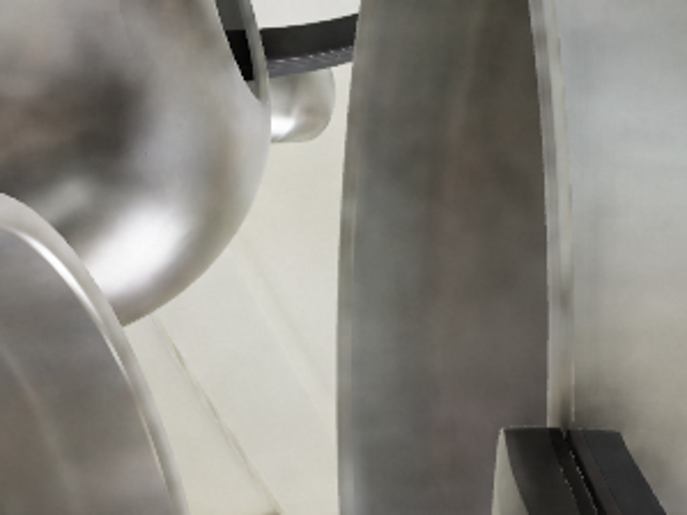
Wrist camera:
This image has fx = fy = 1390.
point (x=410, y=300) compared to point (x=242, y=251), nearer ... Point (x=410, y=300).
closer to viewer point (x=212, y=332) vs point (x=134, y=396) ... Point (x=134, y=396).
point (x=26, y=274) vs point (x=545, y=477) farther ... Point (x=26, y=274).
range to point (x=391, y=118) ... 356 millimeters.
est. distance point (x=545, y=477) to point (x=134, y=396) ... 232 millimeters.
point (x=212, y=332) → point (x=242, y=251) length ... 106 millimeters.
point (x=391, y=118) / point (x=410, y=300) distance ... 49 millimeters.
